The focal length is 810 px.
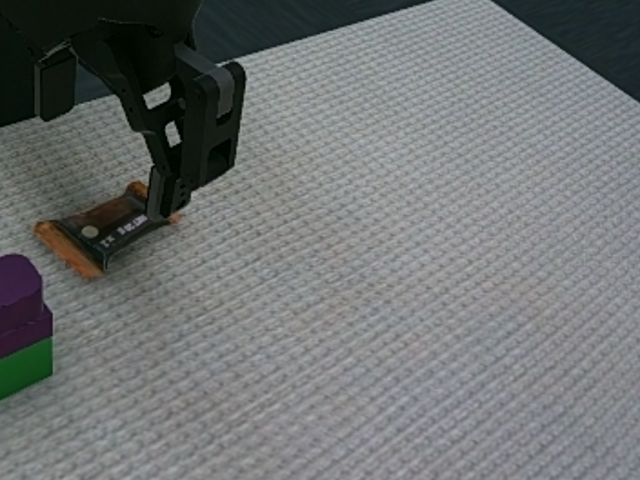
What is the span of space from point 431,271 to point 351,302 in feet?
0.227

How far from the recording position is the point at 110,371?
17.45 inches

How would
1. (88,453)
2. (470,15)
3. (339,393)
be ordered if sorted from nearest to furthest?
(88,453), (339,393), (470,15)

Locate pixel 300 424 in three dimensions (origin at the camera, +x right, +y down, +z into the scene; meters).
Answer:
(-0.011, 0.103, 0.451)

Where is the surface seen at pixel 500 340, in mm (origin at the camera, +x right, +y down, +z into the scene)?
(116, 65, 530)

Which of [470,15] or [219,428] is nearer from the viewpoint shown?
[219,428]

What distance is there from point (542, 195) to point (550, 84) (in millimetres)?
163

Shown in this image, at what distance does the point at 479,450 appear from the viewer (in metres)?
0.468

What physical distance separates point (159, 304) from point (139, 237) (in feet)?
0.162

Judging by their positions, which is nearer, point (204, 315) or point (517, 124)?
point (204, 315)

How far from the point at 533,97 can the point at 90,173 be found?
40.7cm

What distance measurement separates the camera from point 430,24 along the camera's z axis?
78.5 centimetres

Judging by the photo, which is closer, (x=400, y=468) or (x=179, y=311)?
(x=400, y=468)

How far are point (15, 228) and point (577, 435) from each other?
1.201 ft

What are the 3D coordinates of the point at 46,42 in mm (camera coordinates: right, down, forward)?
(-93, -67, 270)

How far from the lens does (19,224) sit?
49.9cm

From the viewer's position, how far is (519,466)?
1.533 ft

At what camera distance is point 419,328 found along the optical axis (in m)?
0.520

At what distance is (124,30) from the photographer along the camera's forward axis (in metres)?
0.347

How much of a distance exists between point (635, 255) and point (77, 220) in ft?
1.336

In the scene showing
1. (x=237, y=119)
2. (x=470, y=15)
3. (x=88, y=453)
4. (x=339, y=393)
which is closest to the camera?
(x=237, y=119)

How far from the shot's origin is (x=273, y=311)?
0.500 meters

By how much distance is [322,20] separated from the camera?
6.978ft
